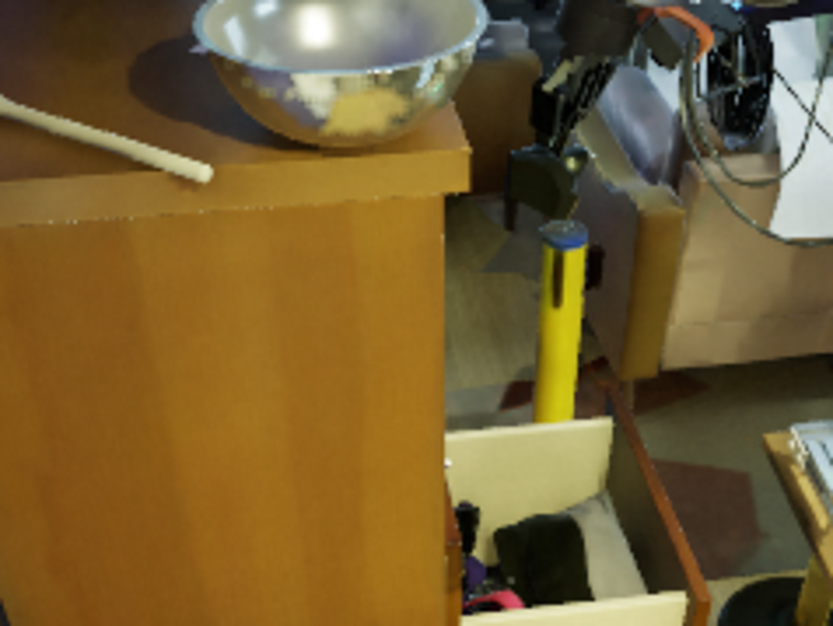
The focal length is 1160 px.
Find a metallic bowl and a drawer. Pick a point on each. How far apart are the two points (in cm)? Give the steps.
Metallic bowl: at (348, 50), depth ≈ 87.2 cm
Drawer: at (449, 592), depth ≈ 108.9 cm
Offset in the image plane ≈ 44.9 cm
Depth offset = 108.9 - 87.2 = 21.7 cm
Straight-line distance = sqrt(offset in the image plane^2 + depth offset^2) = sqrt(44.9^2 + 21.7^2) = 49.9 cm
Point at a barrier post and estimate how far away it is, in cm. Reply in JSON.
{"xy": [568, 239], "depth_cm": 158.6}
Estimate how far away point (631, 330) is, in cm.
263.9
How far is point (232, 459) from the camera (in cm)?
93.3
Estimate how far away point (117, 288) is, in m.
0.818
